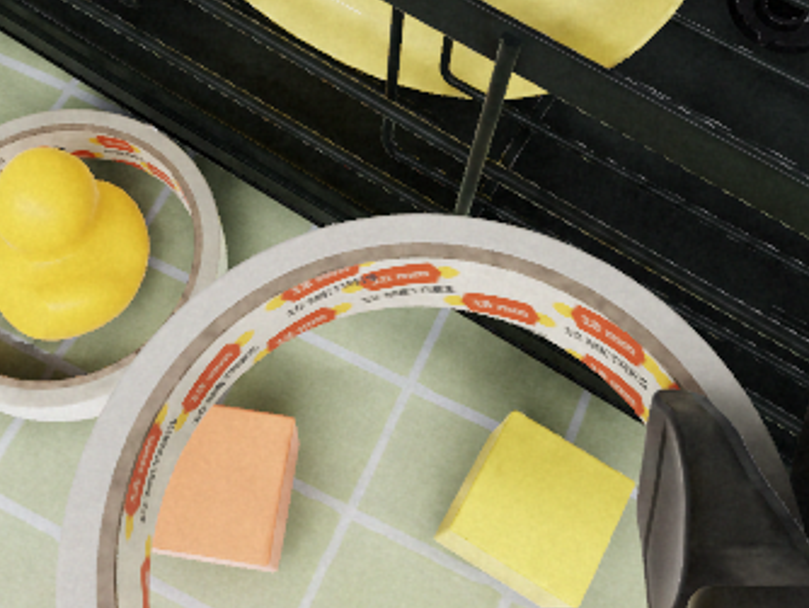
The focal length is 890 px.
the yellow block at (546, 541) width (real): 4.0 cm.
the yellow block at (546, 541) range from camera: 21.0 cm.
